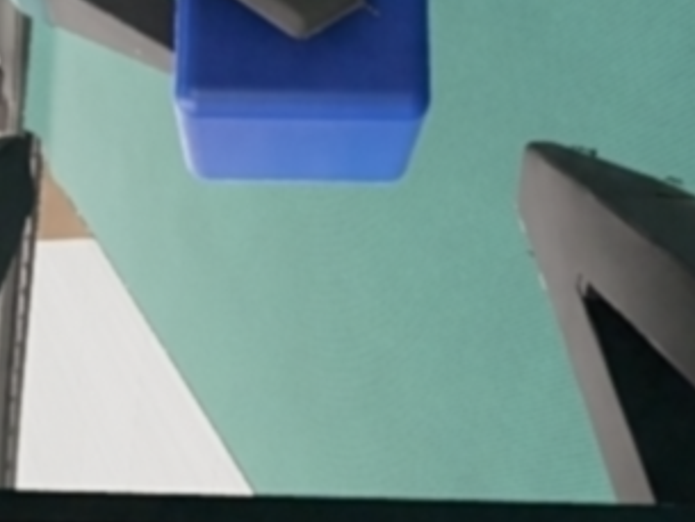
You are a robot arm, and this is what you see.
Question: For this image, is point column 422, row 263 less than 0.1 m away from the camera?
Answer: No.

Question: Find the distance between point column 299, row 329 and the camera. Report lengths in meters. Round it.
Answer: 0.41 m.

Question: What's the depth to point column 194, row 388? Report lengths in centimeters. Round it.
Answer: 51 cm.

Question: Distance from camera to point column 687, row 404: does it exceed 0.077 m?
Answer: Yes.

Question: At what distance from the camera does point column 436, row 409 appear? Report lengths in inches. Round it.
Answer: 13 in.

